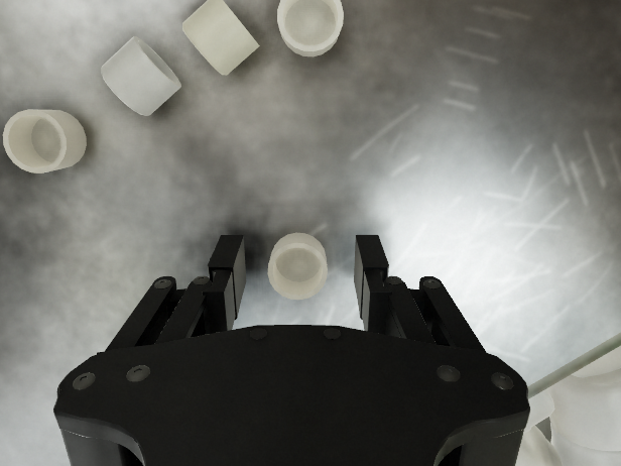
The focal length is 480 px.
Query: Roughly how far is the small white cylinder @ <307, 263> from the small cream cylinder @ <228, 43> in the actual scene?
Result: The direct distance between the small white cylinder @ <307, 263> and the small cream cylinder @ <228, 43> works out to 74 millimeters.
Query: Roughly how far is pixel <454, 109> from pixel <320, 30> in the actual scene?
Result: The direct distance between pixel <454, 109> and pixel <320, 30> works out to 49 millimeters.
Query: Roughly how far is pixel <495, 400> from pixel <317, 331> in the actual scene?
Result: The direct distance between pixel <495, 400> and pixel <317, 331> works out to 38 millimeters.
Query: Roughly how far is pixel <320, 382> from pixel <372, 342> in the actual scene?
Result: The direct distance between pixel <320, 382> and pixel <372, 342> works out to 16 millimeters.
Query: So which is further, the small white cylinder @ <307, 263> or pixel <320, 382>?
Result: As for the small white cylinder @ <307, 263> and pixel <320, 382>, the farther away is the small white cylinder @ <307, 263>.
